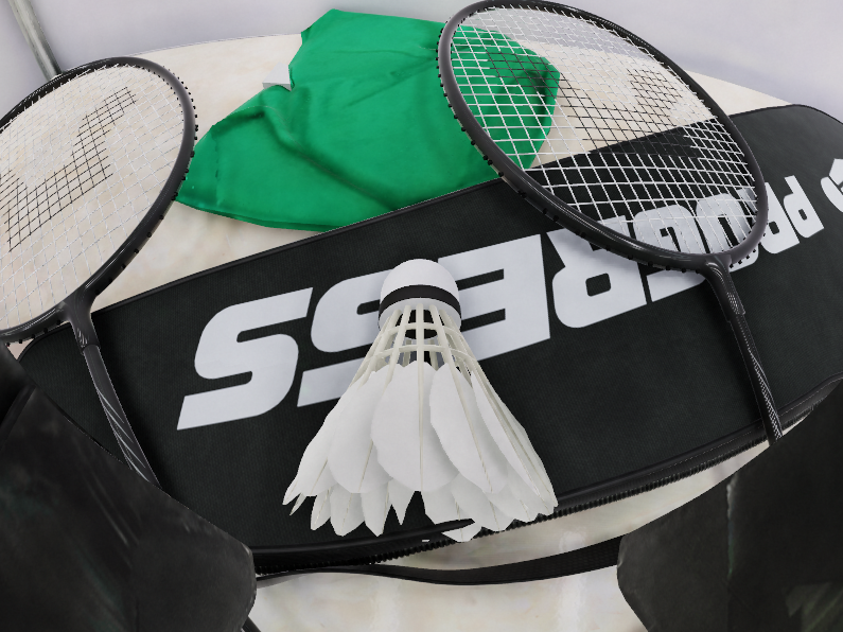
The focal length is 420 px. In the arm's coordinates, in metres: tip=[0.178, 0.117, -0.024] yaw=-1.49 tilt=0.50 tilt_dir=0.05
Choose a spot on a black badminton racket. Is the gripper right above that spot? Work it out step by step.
Black badminton racket: at (618, 246)
Where the gripper would land: (431, 536)
Gap right in the image ≈ 0.074 m
Gap up in the image ≈ 0.097 m
Image right, in the arm's axes = (cos(yaw), sin(yaw)) = (cos(-1.49), sin(-1.49)) = (0.081, -0.997)
Image up, in the arm's axes = (-sin(yaw), cos(yaw)) = (0.997, 0.081)
Move = gap right × image right + gap up × image up = 0.074 × (0.081, -0.997) + 0.097 × (0.997, 0.081) = (0.103, -0.066) m
Target = tip + move = (0.178, 0.117) + (0.103, -0.066) = (0.281, 0.051) m
Length of the move = √(0.103² + (-0.066)²) = 0.122 m
Lined up (within 0.02 m)? 0.122 ≥ 0.02, so no
